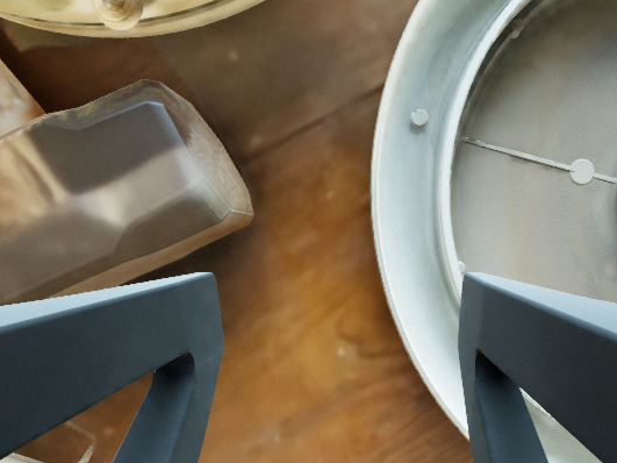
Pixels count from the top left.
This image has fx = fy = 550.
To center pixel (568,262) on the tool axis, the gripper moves 69 mm to the right and 30 mm down.
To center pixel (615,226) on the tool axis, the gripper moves 83 mm to the right and 19 mm down.
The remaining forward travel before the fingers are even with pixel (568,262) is 82 mm.
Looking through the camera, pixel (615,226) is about 177 mm away.
